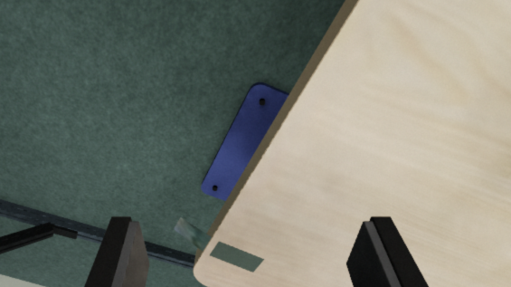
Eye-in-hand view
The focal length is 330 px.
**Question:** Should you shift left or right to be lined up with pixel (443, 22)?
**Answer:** That's right.

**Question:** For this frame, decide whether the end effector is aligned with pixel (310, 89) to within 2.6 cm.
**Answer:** No.

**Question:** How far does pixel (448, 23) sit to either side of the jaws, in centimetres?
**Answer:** 9.8 cm right, more or less.

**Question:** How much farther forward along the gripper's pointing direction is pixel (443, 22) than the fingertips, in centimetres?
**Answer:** About 8.8 cm, forward only.

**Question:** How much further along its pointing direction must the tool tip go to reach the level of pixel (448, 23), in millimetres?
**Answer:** Around 87 mm to go.

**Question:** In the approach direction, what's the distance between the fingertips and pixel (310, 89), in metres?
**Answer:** 0.090 m ahead.

